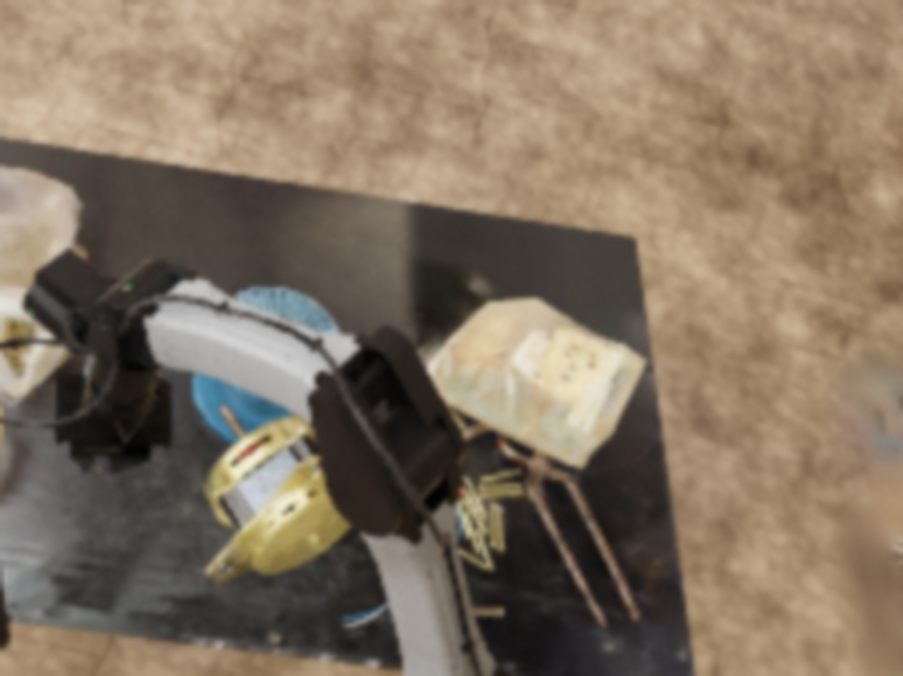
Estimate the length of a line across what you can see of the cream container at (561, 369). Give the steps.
True size ≈ 13.8 cm
Edges: (501, 434), (565, 315)
Size in pixels = √((565 - 501)² + (434 - 315)²) = 135 px
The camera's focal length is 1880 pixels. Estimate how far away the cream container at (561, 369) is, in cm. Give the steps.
Distance = focal length · true size / size in pixels = 1880 · 13.8 / 135 = 192.2 cm
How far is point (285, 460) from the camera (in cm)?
163.6
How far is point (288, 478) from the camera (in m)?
1.59
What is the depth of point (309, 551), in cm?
168.5
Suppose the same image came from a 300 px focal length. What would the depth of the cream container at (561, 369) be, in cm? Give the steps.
Distance = focal length · true size / size in pixels = 300 · 13.8 / 135 = 30.7 cm
